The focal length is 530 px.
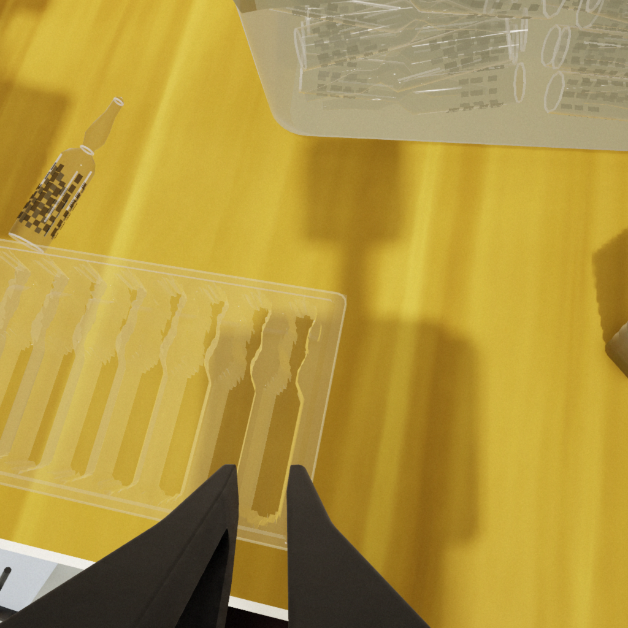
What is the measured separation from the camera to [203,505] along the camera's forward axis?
9.8cm

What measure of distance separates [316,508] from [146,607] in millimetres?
37

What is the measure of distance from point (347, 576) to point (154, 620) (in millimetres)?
26

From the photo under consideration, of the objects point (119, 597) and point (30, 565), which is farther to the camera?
point (30, 565)

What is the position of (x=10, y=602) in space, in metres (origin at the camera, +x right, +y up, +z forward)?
(-0.473, -0.450, 0.832)

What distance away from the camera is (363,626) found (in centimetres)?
6.1

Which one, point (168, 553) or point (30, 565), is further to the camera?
point (30, 565)

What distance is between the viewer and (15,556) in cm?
85.2

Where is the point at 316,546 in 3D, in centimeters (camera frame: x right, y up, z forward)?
(0.0, -3.5, 8.2)

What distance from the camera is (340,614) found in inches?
2.51

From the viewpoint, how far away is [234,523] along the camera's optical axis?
122mm

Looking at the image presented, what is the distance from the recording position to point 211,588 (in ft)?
0.35

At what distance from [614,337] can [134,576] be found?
0.623ft

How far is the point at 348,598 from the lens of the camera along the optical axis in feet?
0.22

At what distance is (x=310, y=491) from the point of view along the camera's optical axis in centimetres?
10.5
